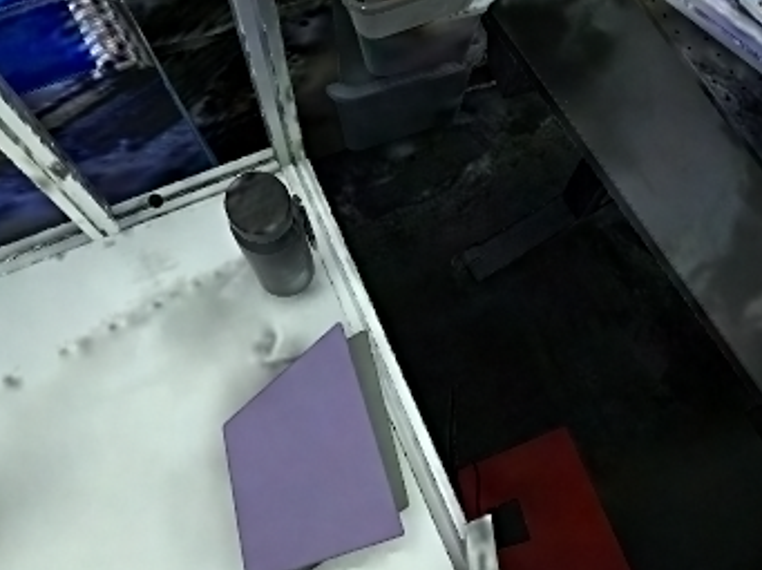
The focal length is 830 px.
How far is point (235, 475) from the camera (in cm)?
94.3
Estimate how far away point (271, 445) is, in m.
0.952
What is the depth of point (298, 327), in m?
1.070
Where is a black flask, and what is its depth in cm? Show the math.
Pixel: (284, 247)
Endpoints: (241, 248), (307, 214)
Size in pixels = sqrt((307 - 241)^2 + (248 - 214)^2) = 74 px
True size ≈ 8.2 cm
Distance = focal length * true size / size in pixels = 830 * 8.2 / 74 = 92.0 cm
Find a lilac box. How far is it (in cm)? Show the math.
Pixel: (331, 479)
Endpoints: (272, 380), (326, 560)
Size in pixels = sqrt((326 - 272)^2 + (560 - 380)^2) = 188 px
True size ≈ 21.4 cm
Distance = focal length * true size / size in pixels = 830 * 21.4 / 188 = 94.5 cm
